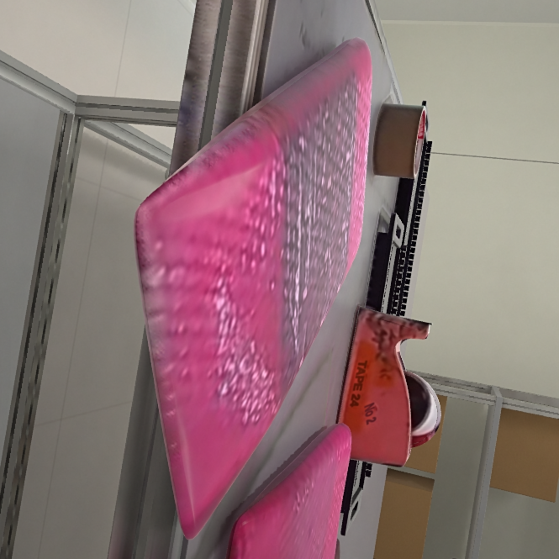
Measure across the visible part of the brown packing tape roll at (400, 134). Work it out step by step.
Physical size: about 8.9 cm
Opposite edges: (395, 177), (402, 104)
Apparent size = sqrt((402 - 395)^2 + (177 - 104)^2) = 73 px
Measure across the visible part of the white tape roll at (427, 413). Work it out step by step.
Physical size: about 8.1 cm
Opposite edges: (421, 377), (426, 442)
Apparent size = sqrt((426 - 421)^2 + (442 - 377)^2) = 65 px
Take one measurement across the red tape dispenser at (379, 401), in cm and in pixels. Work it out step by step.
Physical size: about 18.8 cm
Opposite edges: (369, 462), (394, 315)
Apparent size = sqrt((394 - 369)^2 + (462 - 315)^2) = 149 px
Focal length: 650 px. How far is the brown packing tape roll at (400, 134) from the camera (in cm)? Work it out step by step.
Depth = focal length * physical size / apparent size = 650 * 8.9 / 73 = 79.2 cm
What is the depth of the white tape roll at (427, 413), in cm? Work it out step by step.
Depth = focal length * physical size / apparent size = 650 * 8.1 / 65 = 81.0 cm
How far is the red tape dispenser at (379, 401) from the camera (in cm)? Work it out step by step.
Depth = focal length * physical size / apparent size = 650 * 18.8 / 149 = 82.0 cm
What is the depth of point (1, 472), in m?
1.278
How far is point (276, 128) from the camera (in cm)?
32.6
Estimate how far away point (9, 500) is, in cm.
126.8
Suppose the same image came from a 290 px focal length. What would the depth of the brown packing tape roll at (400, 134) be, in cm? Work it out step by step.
Depth = focal length * physical size / apparent size = 290 * 8.9 / 73 = 35.4 cm
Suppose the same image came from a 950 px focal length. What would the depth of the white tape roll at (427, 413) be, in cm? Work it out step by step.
Depth = focal length * physical size / apparent size = 950 * 8.1 / 65 = 118.4 cm
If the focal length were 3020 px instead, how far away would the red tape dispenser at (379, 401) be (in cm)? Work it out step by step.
Depth = focal length * physical size / apparent size = 3020 * 18.8 / 149 = 381.0 cm
